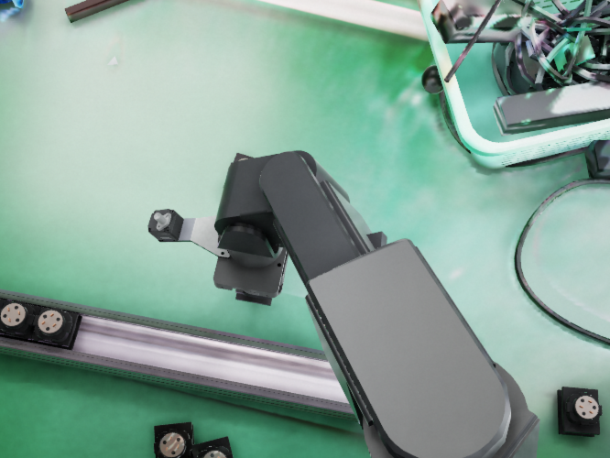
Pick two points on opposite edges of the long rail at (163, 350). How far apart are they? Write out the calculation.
True span ≈ 7.2 cm
Edges: (157, 383), (169, 321)
Span in the image = √((169 - 157)² + (383 - 321)²) = 63 px
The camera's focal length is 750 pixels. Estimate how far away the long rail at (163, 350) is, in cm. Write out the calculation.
Depth = focal length · true span / span in the image = 750 · 7.2 / 63 = 85.7 cm
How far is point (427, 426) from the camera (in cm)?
43.2
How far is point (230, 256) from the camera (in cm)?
74.2
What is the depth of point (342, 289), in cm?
50.0
